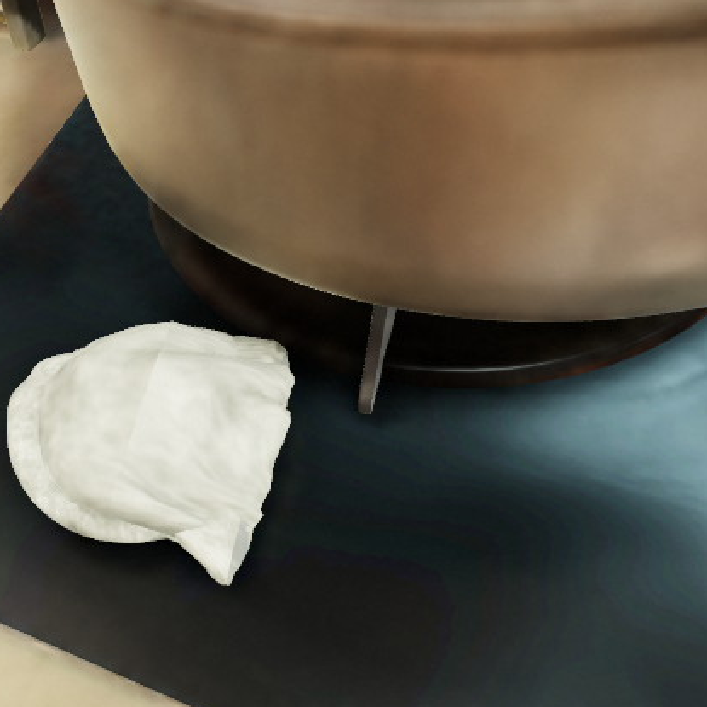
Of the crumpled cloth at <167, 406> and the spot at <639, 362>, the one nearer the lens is the crumpled cloth at <167, 406>.
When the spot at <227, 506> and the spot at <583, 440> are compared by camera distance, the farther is the spot at <583, 440>.
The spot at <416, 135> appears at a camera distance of 14.8 centimetres.
